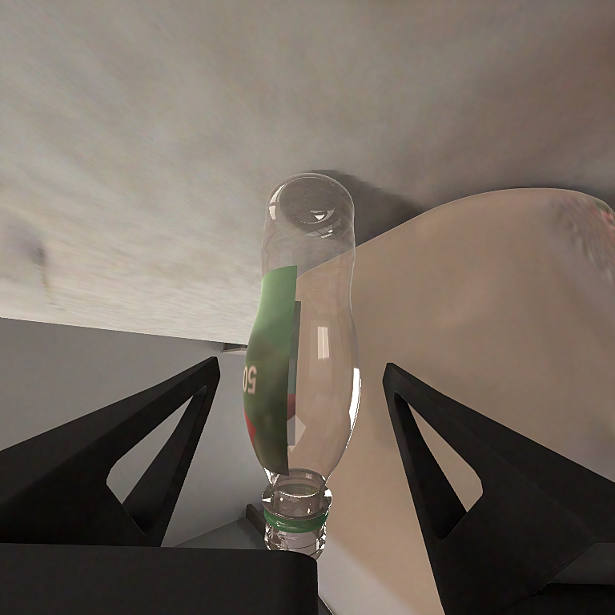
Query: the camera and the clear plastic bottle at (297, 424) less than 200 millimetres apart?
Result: yes
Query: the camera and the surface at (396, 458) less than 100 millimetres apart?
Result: no
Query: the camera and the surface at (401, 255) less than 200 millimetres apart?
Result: yes
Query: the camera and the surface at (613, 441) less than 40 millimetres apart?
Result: no
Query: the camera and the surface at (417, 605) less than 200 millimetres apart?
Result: yes
